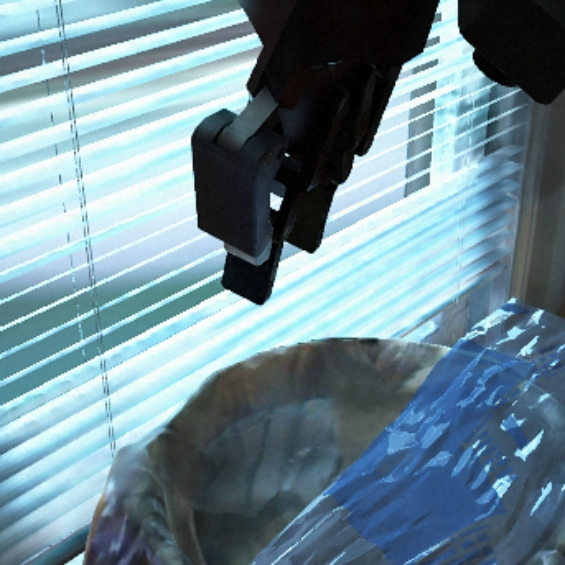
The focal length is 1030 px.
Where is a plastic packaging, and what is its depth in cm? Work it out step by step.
Pixel: (468, 491)
Edge pixels: (397, 418), (538, 550)
Apparent size = sqrt((538 - 397)^2 + (550 - 418)^2) = 193 px
Real size: about 9.7 cm
Depth = focal length * real size / apparent size = 1030 * 9.7 / 193 = 51.8 cm
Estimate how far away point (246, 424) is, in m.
0.594
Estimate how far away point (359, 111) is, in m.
0.415
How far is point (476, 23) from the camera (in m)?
0.300
